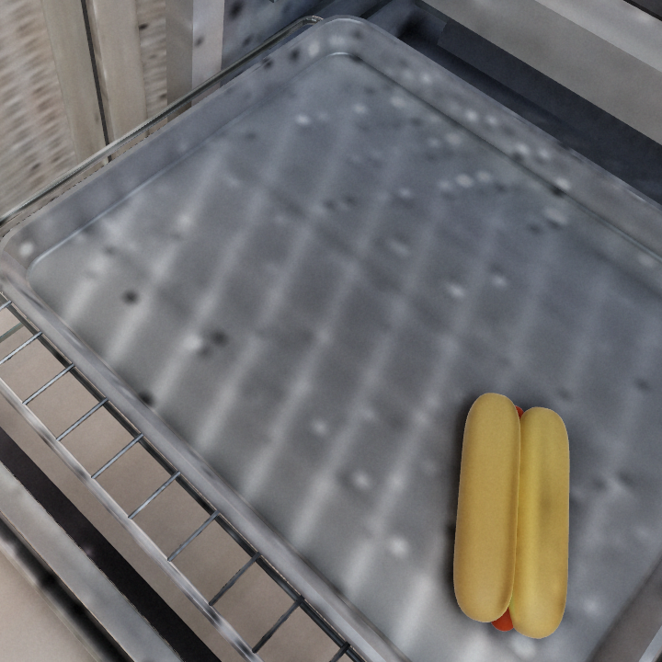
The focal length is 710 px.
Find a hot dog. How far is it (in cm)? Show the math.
Pixel: (518, 544)
Opposite edges: (507, 630), (519, 407)
Size in pixels = √((519 − 507)² + (630 − 407)²) = 223 px
Real size ≈ 7.2 cm
Distance = focal length × real size ÷ size in pixels = 710 × 7.2 ÷ 223 = 22.9 cm
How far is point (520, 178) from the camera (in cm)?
30.5
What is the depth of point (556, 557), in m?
0.21
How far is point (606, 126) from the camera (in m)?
0.39
